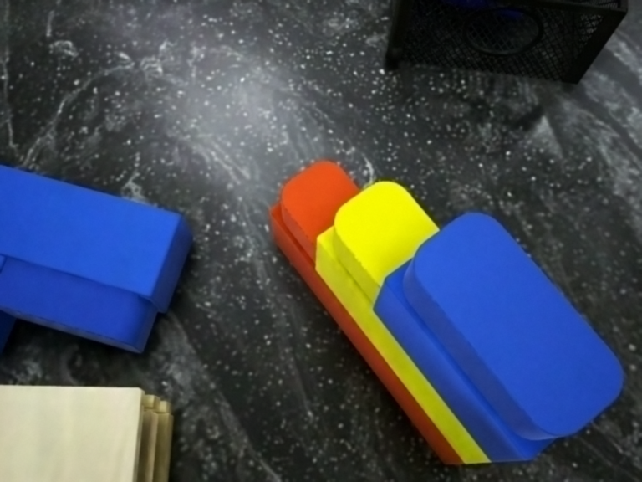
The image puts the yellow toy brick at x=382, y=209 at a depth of 8.7 inches.
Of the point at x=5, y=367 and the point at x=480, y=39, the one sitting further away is the point at x=480, y=39.
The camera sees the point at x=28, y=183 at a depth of 11.5 inches.
